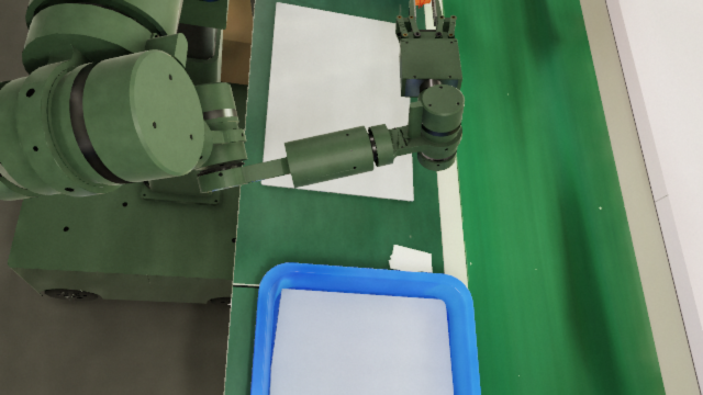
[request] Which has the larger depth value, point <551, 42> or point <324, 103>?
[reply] Point <551, 42>
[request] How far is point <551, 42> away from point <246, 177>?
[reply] Around 859 mm
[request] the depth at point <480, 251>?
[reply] Around 999 mm
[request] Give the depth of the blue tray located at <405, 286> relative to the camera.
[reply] Around 903 mm
